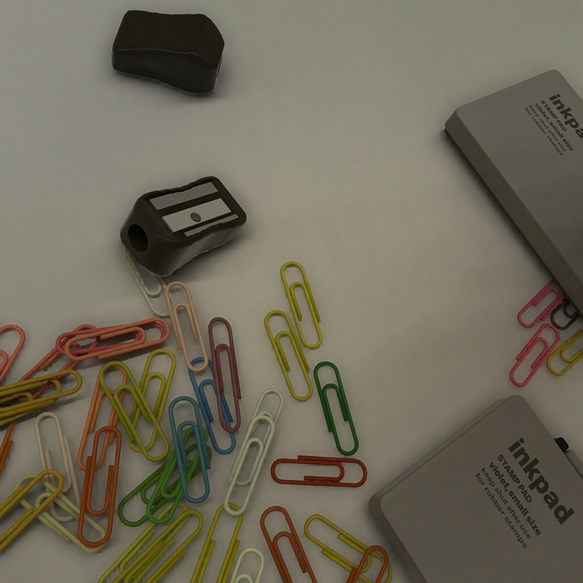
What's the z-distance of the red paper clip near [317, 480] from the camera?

Roughly 6.6 inches.

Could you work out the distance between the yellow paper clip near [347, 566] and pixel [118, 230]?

Roughly 4.6 inches.

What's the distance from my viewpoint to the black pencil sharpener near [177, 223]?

Roughly 6.6 inches.

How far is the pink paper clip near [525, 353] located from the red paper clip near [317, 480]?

Roughly 3.3 inches.

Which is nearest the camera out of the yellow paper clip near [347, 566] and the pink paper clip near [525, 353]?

The yellow paper clip.

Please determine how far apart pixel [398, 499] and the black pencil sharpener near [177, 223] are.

Roughly 3.8 inches.

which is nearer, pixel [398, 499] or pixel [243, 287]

Pixel [398, 499].

